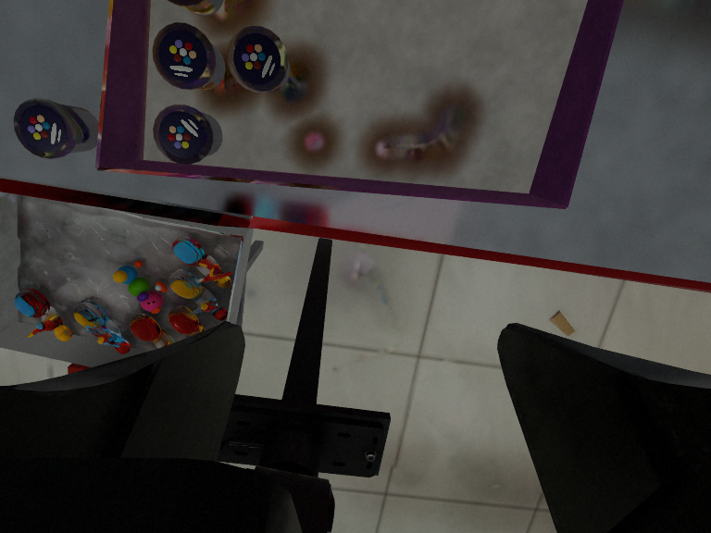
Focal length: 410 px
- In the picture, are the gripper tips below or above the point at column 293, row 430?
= Above.
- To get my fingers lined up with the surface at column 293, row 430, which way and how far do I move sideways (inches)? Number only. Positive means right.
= -2.7
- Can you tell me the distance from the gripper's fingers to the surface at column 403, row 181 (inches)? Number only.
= 11.7
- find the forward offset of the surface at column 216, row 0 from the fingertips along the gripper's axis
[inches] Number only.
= 12.4
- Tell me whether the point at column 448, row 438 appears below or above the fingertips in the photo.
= Below.
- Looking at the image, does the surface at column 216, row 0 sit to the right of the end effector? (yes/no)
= No.
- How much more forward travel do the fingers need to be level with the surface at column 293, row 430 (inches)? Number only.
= 4.5
